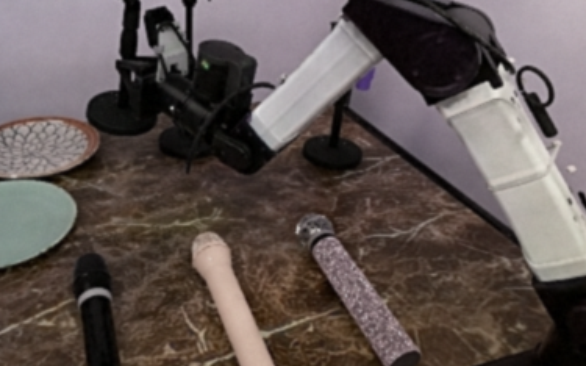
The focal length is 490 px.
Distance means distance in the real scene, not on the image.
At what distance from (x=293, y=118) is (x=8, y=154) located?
1.833ft

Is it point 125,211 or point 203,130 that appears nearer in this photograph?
point 203,130

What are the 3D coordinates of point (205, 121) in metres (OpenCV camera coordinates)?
(-0.107, -0.075, 0.579)

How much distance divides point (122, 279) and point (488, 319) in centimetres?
44.6

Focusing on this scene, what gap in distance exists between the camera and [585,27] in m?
0.691

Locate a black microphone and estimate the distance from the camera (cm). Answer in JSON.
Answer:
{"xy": [103, 337], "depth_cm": 49.4}

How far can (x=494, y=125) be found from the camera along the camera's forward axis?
45.6 centimetres

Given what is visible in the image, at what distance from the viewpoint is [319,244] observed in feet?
2.159

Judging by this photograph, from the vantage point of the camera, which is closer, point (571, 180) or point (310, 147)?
point (571, 180)

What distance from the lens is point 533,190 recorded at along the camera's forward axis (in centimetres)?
47.0

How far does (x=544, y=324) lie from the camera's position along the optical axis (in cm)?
64.7

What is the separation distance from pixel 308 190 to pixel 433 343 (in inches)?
12.41

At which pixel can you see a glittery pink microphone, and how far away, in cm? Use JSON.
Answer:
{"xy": [375, 329], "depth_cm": 56.0}

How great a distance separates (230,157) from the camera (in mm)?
582

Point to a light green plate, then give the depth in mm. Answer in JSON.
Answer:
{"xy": [10, 224], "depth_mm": 656}

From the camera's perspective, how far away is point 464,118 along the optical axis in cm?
46.0

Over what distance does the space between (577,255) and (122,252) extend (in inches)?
19.94

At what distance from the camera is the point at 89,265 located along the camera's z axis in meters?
0.559

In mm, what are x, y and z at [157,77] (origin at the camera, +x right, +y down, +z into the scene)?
(-180, -139, 622)

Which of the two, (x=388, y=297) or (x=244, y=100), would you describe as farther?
(x=388, y=297)
